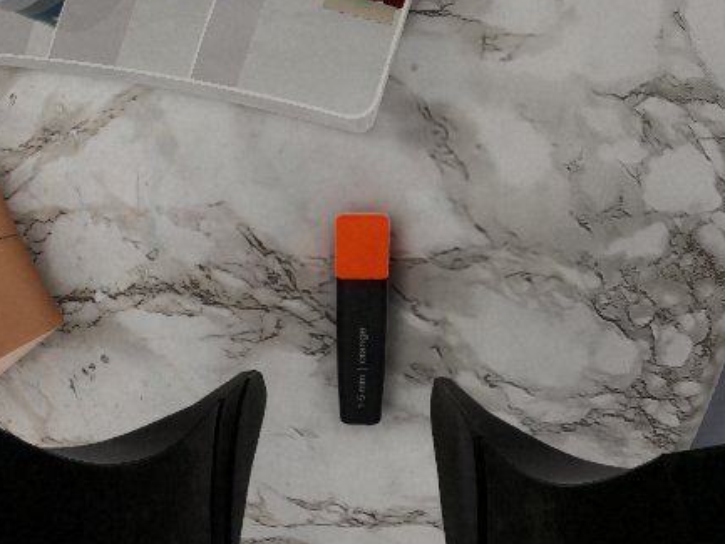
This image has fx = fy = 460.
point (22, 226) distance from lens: 219 mm.
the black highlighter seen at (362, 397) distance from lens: 216 mm.
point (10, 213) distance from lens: 217 mm.
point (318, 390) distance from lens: 232 mm.
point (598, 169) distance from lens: 206 mm.
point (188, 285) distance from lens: 223 mm.
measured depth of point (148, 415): 239 mm.
